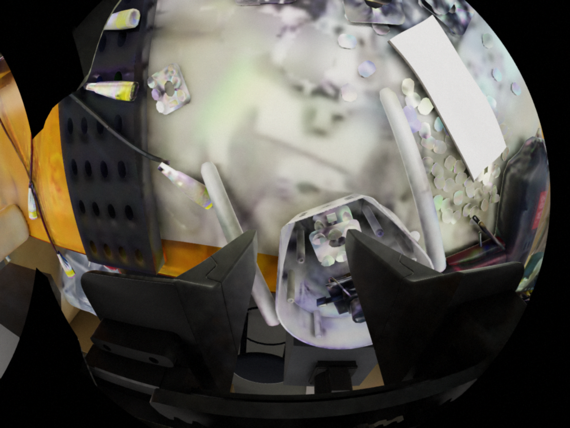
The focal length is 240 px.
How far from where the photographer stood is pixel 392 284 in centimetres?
6.9

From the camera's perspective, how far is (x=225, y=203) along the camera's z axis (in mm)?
171

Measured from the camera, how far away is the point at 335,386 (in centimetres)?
26.3

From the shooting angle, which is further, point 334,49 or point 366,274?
point 334,49

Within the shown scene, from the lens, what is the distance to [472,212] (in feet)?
0.620

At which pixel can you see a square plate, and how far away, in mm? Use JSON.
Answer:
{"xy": [352, 6], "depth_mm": 119}

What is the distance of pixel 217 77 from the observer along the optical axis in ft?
0.504

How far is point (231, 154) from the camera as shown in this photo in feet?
0.590

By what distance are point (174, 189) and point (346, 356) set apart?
12.31 inches

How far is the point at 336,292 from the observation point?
0.182m

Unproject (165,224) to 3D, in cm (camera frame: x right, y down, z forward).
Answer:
(-11.3, 1.0, 21.1)

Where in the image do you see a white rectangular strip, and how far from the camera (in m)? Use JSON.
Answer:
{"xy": [437, 80], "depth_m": 0.137}

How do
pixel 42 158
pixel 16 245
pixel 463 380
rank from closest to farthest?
pixel 463 380 < pixel 42 158 < pixel 16 245

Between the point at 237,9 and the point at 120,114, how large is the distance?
0.386 feet

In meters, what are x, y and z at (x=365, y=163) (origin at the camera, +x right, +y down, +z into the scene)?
(0.062, -0.039, 0.178)

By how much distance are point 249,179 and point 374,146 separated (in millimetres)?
101

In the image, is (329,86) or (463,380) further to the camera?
(329,86)

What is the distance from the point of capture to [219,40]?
0.461 feet

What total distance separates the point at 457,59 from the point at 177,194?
10.24 inches
